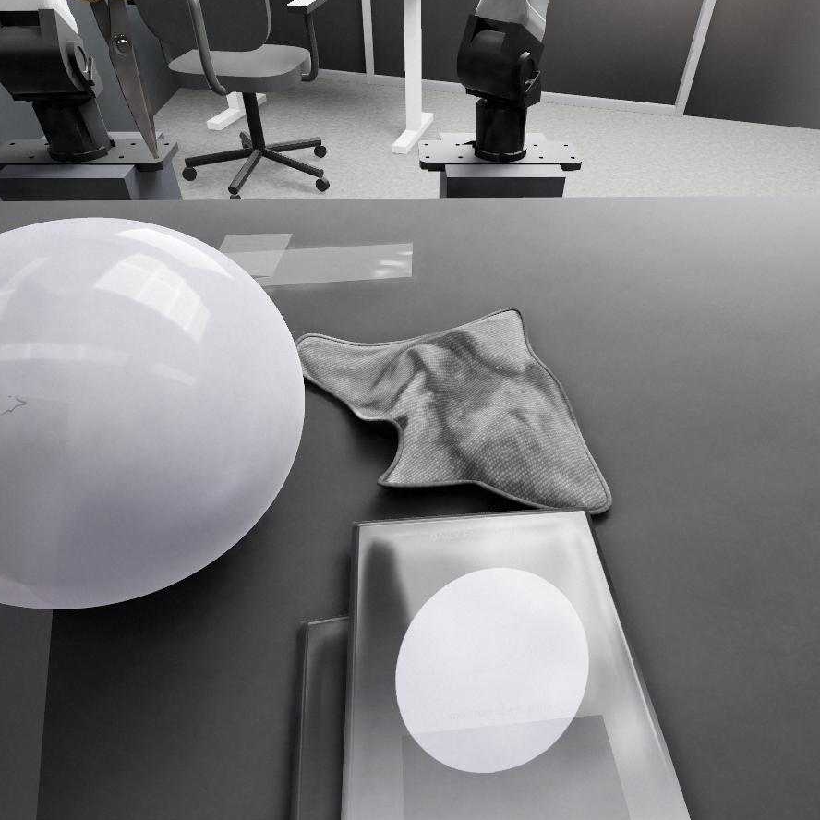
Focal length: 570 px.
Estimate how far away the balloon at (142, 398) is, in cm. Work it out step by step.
Actual size ≈ 14.9 cm
Endpoints: (73, 219), (207, 564)
Apparent size = √((207 − 73)² + (564 − 219)²) = 370 px
Distance = focal length × actual size / apparent size = 570 × 14.9 / 370 = 23.0 cm
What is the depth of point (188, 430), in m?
0.207
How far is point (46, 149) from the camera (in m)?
0.679
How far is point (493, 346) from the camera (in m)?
0.402
